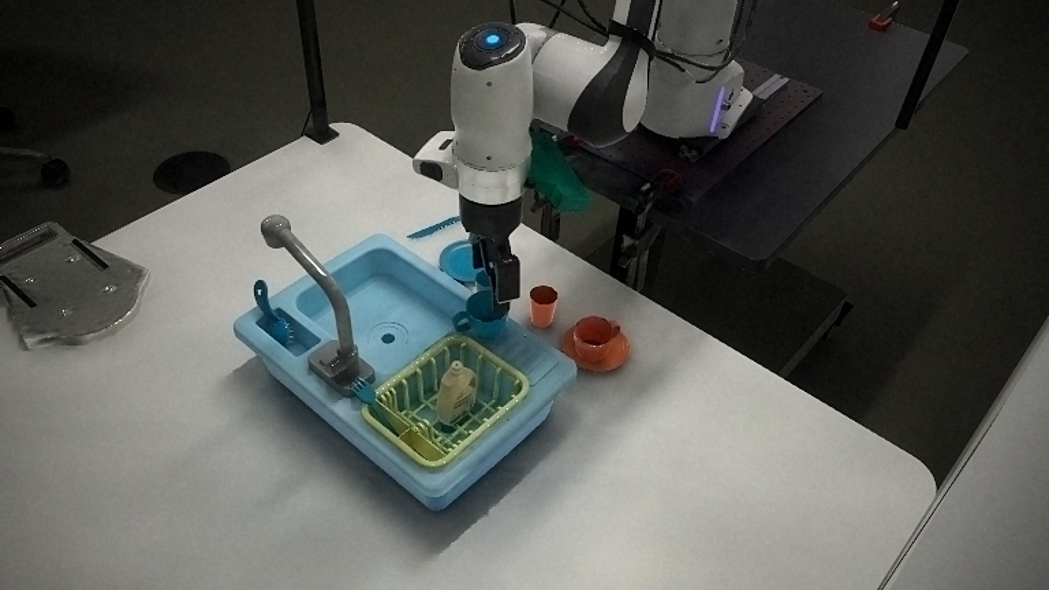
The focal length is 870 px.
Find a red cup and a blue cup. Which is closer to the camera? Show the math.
Red cup: pixel (588, 342), depth ≈ 128.6 cm
Blue cup: pixel (478, 312), depth ≈ 116.5 cm
Compare the depths: 116.5 < 128.6
Closer: blue cup
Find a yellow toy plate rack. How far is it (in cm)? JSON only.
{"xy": [418, 450], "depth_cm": 106.0}
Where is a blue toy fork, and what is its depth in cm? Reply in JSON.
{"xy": [369, 392], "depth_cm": 105.9}
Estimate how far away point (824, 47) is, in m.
1.759
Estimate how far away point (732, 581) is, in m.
1.028
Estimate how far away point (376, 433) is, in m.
1.034
